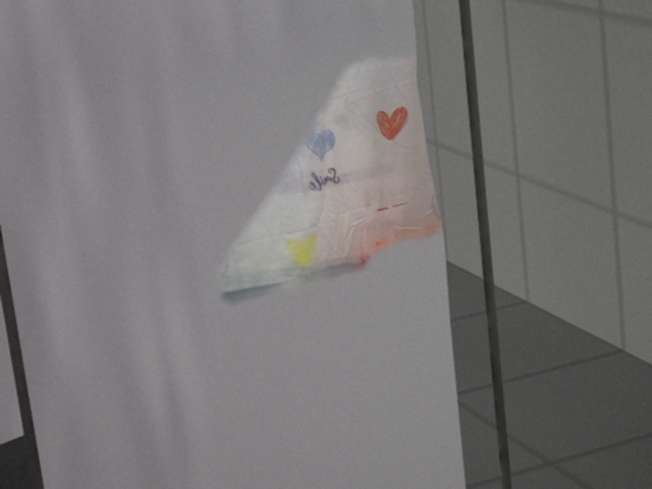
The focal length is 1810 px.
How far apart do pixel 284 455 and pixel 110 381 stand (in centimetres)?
47.5

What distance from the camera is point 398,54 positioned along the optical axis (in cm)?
416.0

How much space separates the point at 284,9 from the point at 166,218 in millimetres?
528

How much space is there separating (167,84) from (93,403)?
2.380 feet

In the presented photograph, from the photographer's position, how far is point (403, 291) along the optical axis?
4.270 m

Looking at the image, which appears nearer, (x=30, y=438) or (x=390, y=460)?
(x=30, y=438)

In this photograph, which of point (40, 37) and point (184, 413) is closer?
point (40, 37)

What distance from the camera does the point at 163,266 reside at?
13.090 ft

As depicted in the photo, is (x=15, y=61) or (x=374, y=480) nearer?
(x=15, y=61)

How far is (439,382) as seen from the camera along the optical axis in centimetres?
436.9

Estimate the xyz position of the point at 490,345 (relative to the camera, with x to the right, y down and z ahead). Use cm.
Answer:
(39.2, 24.1, 430.8)

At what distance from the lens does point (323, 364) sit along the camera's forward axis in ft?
13.819

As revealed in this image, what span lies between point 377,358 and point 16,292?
896mm

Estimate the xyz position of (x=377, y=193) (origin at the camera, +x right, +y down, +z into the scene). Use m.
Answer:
(0.119, -0.119, 4.195)

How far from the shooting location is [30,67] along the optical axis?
3.761m

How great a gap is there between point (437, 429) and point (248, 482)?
0.505 metres

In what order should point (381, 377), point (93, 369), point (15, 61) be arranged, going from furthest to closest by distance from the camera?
point (381, 377), point (93, 369), point (15, 61)

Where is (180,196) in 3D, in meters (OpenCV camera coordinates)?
(-0.318, -0.106, 3.968)

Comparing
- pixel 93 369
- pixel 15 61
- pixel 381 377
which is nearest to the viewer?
pixel 15 61

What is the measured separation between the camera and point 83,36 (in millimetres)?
3792

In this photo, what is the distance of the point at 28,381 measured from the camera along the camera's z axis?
3.926 m

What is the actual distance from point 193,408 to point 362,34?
92.9 cm

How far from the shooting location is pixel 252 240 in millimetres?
4061
